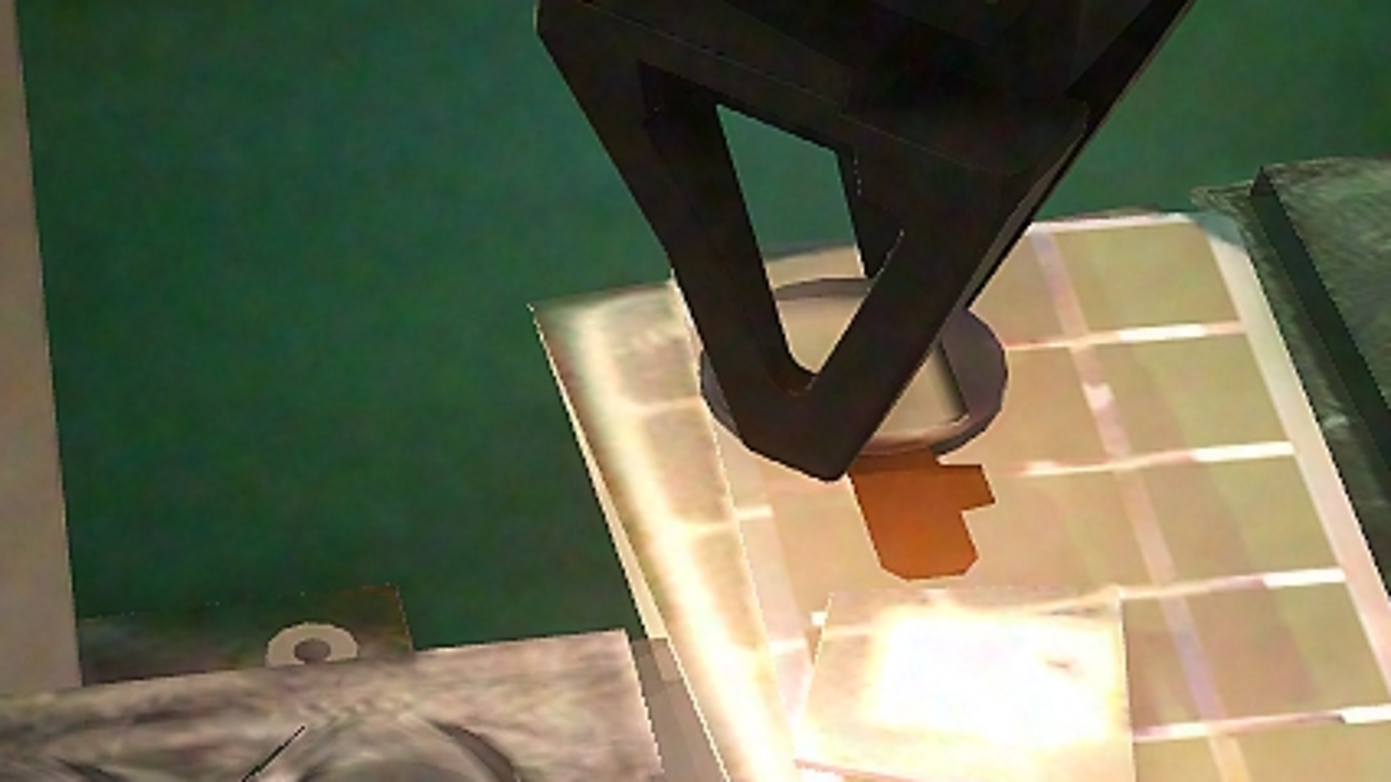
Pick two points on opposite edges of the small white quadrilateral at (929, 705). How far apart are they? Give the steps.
Real span ≈ 4.7 cm
Edges: (805, 705), (1129, 705)
Apparent span = 1129 - 805 = 324 px
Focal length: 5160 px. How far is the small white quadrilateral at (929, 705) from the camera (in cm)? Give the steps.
Depth = focal length · real span / apparent span = 5160 · 4.7 / 324 = 74.9 cm
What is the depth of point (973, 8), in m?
0.585
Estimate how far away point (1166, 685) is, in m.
0.748
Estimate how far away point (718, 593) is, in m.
0.765
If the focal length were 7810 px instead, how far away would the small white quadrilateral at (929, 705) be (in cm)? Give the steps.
Depth = focal length · real span / apparent span = 7810 · 4.7 / 324 = 113.3 cm
